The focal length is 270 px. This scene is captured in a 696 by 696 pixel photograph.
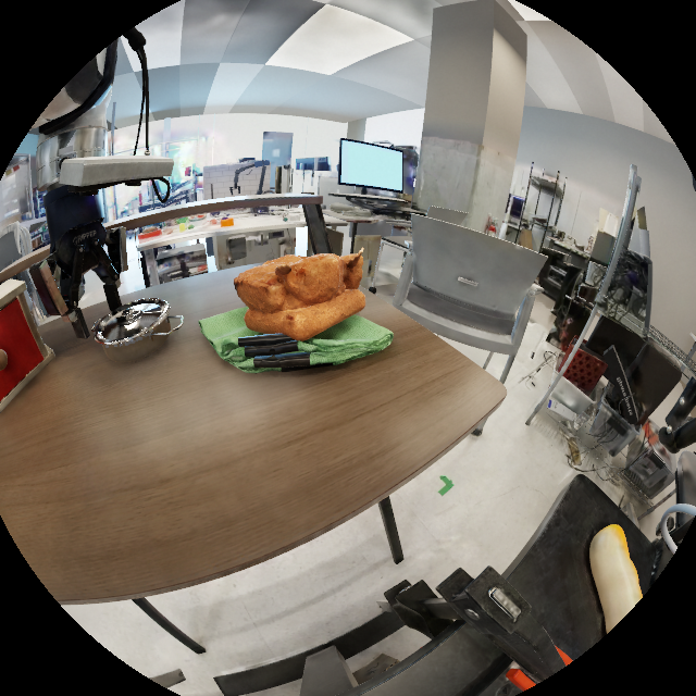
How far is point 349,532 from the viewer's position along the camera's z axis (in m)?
0.692

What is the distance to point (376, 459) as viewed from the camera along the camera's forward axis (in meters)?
0.169

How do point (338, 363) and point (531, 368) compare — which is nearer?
point (338, 363)

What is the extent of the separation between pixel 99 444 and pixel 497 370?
1.714m

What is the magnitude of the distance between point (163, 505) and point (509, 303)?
95.8 centimetres

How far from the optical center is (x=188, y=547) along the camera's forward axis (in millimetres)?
101

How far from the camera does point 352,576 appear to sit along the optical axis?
1.873 feet

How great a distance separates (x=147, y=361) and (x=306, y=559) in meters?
0.725

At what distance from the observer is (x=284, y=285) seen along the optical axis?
0.706 feet

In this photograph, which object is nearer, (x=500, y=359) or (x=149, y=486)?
(x=149, y=486)

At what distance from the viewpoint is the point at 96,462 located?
12.2 centimetres

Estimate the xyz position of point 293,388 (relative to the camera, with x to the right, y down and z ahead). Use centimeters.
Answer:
(-4.6, 3.4, 21.7)

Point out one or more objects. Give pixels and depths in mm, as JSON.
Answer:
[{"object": "silver metal pot", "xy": [152, 337], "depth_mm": 221}, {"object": "green cloth", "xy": [295, 357], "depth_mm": 218}, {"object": "orange cloth", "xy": [295, 297], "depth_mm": 217}]

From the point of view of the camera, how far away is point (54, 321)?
0.841 ft

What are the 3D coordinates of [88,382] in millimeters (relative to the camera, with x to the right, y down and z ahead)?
(-268, 35, 180)

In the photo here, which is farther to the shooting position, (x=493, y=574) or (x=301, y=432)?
(x=301, y=432)

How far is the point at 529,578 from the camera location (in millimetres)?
89

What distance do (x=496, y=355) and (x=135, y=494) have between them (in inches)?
72.57
